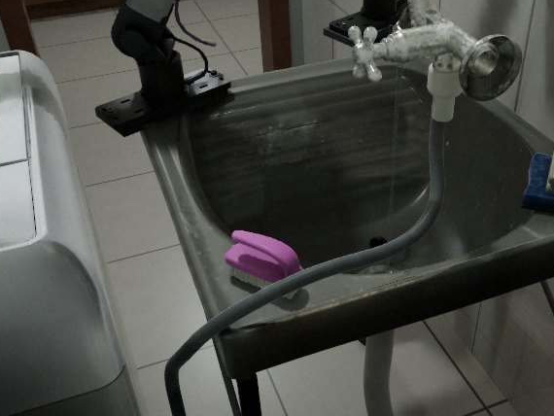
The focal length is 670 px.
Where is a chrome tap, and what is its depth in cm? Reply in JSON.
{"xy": [467, 55], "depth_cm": 53.4}
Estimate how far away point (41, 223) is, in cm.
55.9
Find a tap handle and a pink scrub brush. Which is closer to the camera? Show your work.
Tap handle: at (365, 46), depth ~ 56.2 cm
Pink scrub brush: at (259, 257), depth ~ 69.0 cm
Depths: 56.2 < 69.0
Closer to the camera: tap handle
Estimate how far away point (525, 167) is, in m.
0.90
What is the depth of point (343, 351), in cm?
175.2
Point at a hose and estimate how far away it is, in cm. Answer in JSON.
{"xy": [258, 297], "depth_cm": 60.9}
